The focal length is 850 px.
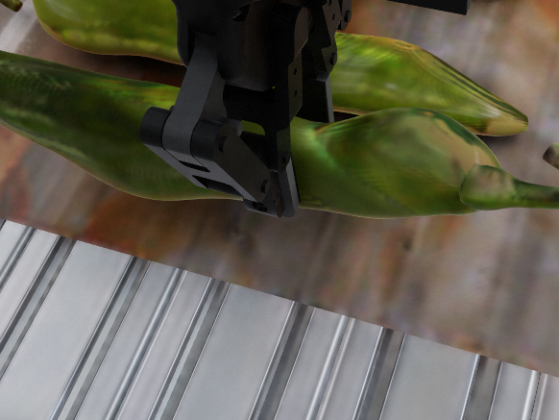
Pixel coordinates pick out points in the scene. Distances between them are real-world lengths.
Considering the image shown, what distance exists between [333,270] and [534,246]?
8.7 centimetres

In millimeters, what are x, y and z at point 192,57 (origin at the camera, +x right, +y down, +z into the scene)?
(-26, -46, 253)

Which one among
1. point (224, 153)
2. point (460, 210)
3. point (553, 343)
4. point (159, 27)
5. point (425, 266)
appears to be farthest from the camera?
point (159, 27)

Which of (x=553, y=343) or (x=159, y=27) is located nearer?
(x=553, y=343)

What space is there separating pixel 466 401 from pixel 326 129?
0.391ft

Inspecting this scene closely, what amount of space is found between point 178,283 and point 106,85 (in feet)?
0.30

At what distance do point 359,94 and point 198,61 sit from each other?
0.478 ft

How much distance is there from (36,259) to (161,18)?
0.432ft

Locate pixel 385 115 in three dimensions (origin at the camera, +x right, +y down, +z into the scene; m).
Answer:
(0.039, -0.034, 0.308)

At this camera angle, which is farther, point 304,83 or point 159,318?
point 159,318

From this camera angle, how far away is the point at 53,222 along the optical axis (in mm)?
406

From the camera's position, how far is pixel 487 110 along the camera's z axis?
376 mm

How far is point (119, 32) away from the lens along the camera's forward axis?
42.4 cm

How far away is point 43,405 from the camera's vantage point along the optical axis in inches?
14.16

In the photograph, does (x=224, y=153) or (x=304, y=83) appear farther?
(x=304, y=83)

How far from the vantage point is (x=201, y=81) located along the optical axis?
250 millimetres

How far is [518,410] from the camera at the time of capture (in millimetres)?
325

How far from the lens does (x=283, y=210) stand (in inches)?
13.41

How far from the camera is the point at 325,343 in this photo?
13.88 inches

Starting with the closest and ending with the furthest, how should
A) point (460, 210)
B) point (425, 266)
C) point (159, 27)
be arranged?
point (460, 210) → point (425, 266) → point (159, 27)

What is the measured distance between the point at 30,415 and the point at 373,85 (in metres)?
0.20

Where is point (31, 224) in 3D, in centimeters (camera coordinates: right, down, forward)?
(-11.8, 0.7, 40.8)

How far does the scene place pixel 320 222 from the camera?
382mm
